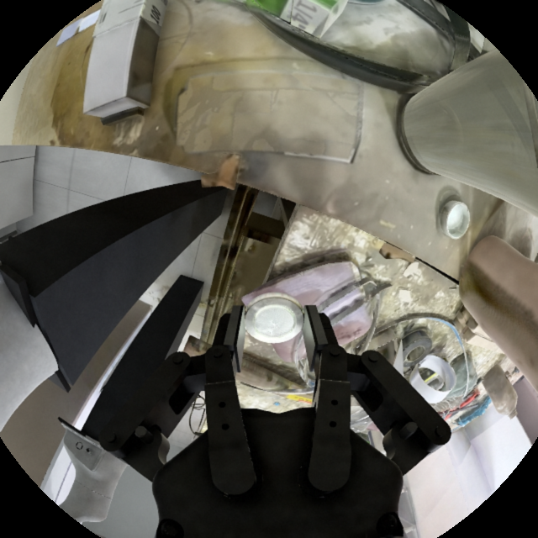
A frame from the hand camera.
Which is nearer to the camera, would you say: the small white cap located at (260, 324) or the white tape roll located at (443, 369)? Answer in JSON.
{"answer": "small white cap"}
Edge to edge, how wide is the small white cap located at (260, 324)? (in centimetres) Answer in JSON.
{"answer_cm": 3.7}
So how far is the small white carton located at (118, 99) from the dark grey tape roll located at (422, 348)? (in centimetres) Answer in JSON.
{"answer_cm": 44.5}
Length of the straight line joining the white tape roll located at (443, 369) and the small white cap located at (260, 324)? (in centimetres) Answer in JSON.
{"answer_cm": 39.3}
